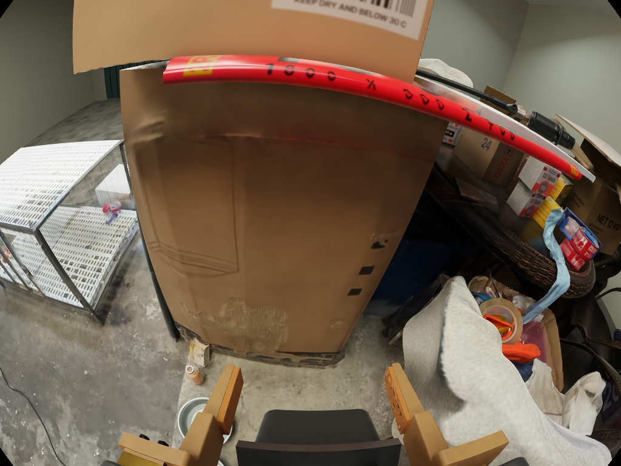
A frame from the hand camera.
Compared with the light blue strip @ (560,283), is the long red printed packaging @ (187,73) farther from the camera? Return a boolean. False
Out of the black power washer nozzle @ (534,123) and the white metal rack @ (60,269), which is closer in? The black power washer nozzle.
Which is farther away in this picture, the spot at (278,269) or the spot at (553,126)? The spot at (278,269).
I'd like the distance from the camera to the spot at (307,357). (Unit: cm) Approximately 81.4 centimetres.
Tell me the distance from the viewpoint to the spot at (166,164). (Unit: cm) Approximately 36.8 centimetres.
